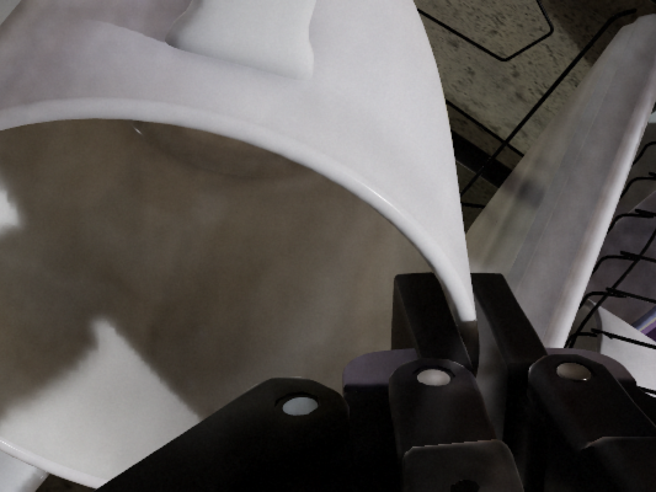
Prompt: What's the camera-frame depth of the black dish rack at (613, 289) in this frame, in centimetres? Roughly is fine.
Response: 34

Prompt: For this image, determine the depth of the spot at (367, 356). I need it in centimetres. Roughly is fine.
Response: 14

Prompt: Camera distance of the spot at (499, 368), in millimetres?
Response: 143

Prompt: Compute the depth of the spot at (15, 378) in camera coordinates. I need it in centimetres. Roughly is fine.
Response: 19

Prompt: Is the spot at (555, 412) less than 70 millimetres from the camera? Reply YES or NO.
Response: NO

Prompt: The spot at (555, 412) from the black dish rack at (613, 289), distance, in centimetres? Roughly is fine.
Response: 24

